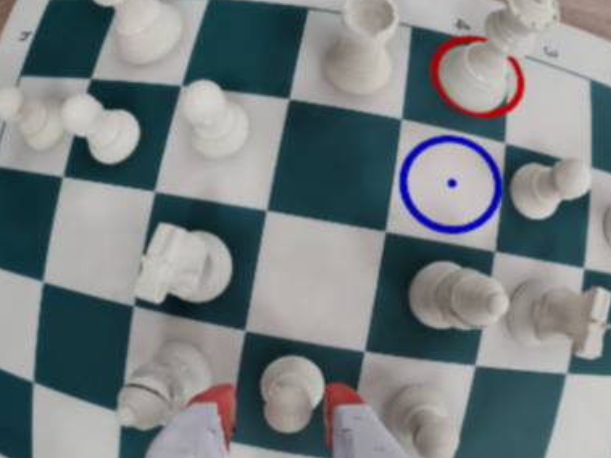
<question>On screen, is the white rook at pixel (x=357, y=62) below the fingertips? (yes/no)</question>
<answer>No.</answer>
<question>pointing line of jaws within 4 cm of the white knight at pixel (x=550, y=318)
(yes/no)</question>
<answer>no</answer>
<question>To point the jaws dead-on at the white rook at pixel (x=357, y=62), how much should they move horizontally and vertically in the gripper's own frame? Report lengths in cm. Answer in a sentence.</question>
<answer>The alignment correction needed for the white rook at pixel (x=357, y=62) in the gripper's frame is 2.4 cm to the right and 7.7 cm up.</answer>
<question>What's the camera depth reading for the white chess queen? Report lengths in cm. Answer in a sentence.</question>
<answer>The estimated depth of the white chess queen from the camera is 12.9 cm.</answer>
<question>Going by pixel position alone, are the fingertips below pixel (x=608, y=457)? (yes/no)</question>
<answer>No.</answer>
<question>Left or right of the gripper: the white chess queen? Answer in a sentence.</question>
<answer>To center on the white chess queen, the arm must translate right.</answer>
